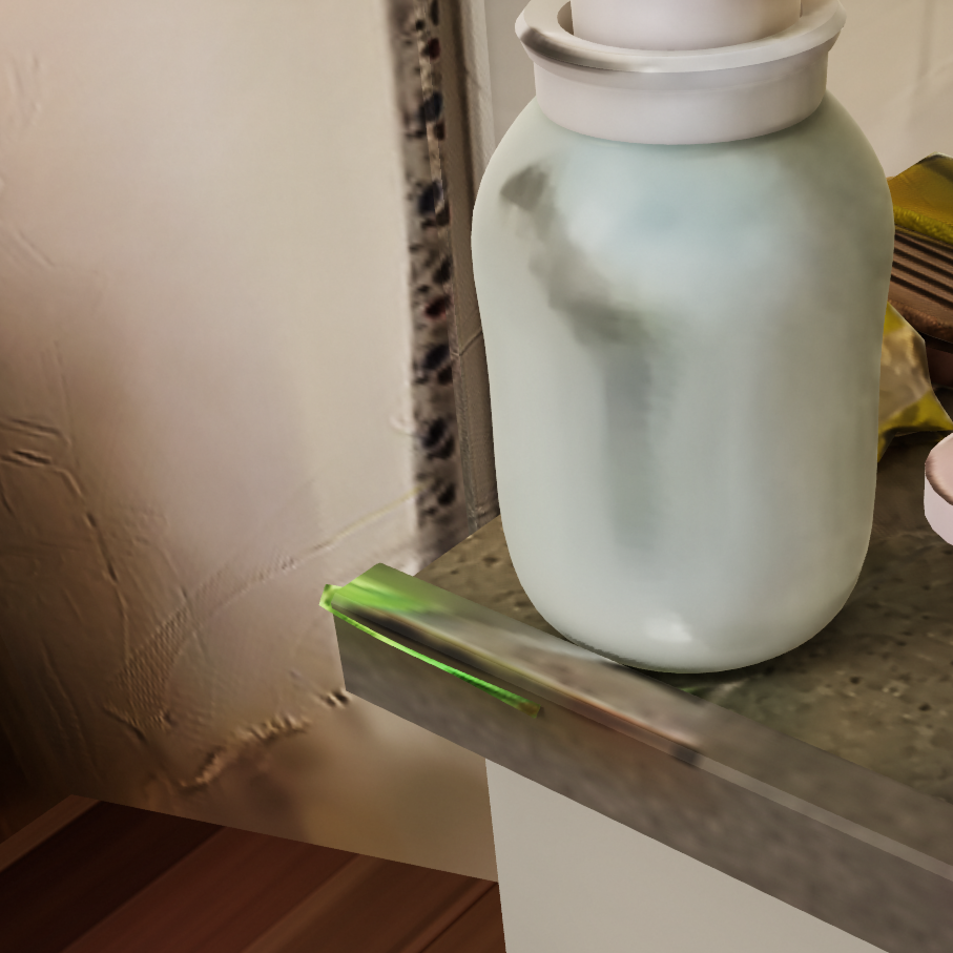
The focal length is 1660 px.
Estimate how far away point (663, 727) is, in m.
0.568
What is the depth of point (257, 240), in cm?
142.1
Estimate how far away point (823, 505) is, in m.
0.570
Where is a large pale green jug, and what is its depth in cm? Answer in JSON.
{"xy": [607, 260], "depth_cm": 50.3}
